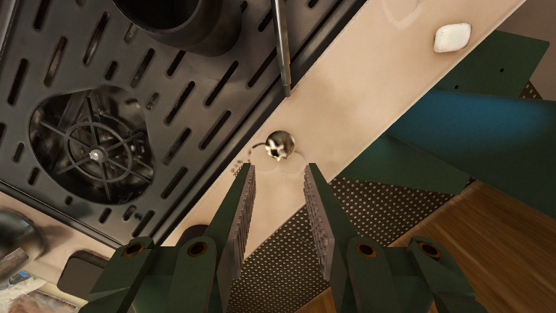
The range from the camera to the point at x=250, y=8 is 5.6 inches.
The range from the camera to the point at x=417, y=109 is 20.5 inches.
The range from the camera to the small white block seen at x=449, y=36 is 5.5 inches.
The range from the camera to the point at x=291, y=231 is 49.5 inches.
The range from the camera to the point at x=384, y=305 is 1.9 inches.
